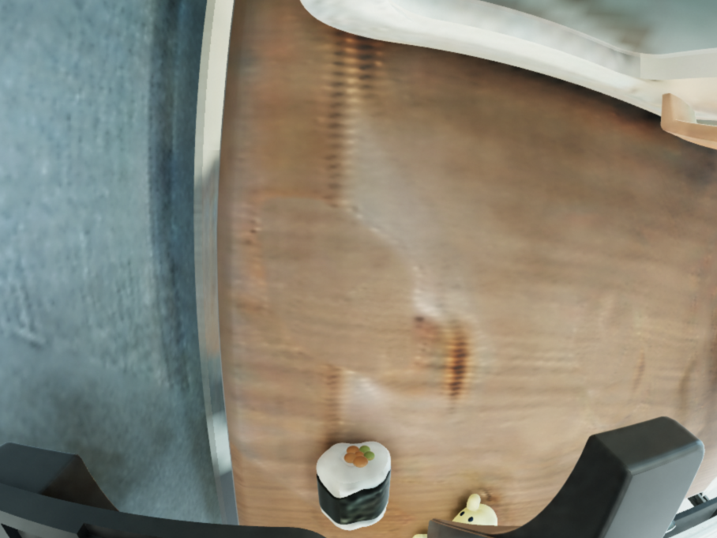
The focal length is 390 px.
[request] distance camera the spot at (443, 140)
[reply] 0.135 metres
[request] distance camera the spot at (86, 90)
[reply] 0.094 metres
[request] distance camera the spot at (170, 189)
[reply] 0.148 metres
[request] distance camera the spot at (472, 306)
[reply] 0.154 metres
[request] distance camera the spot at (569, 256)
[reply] 0.152 metres
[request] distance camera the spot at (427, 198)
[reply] 0.141 metres
